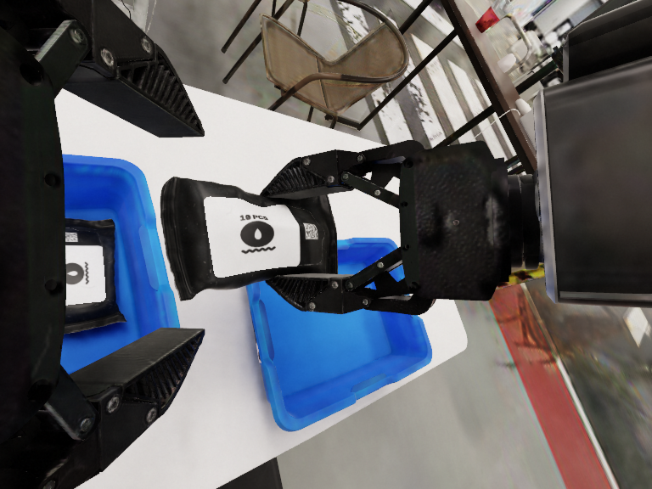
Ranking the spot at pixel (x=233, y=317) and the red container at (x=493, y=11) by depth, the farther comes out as the red container at (x=493, y=11).
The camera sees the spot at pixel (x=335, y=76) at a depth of 44 inches.
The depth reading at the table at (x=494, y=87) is 47 inches.
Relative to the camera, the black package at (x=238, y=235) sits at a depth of 8 inches.
